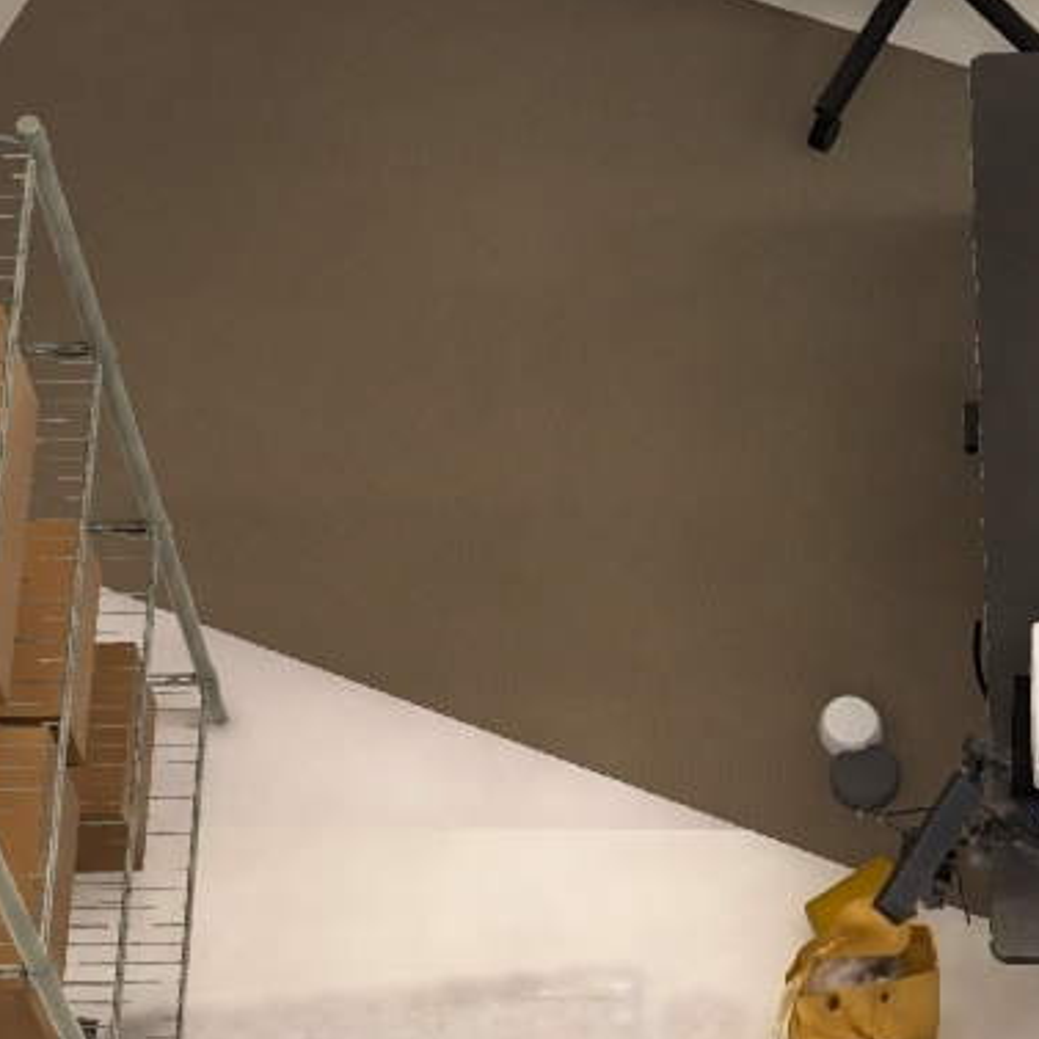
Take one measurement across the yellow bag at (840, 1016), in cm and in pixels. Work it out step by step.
Actual size ≈ 20.7 cm
Endpoints: (777, 1016), (939, 1016)
Size in the image = 939 - 777 = 162 px
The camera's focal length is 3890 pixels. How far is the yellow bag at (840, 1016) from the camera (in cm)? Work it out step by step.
Distance from the camera = focal length × actual size / size in the image = 3890 × 20.7 / 162 = 497.1 cm
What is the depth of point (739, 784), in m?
5.091
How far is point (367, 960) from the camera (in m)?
4.988
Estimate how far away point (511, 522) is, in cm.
531.7
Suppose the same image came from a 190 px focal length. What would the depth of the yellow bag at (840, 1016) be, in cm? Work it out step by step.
Distance from the camera = focal length × actual size / size in the image = 190 × 20.7 / 162 = 24.3 cm
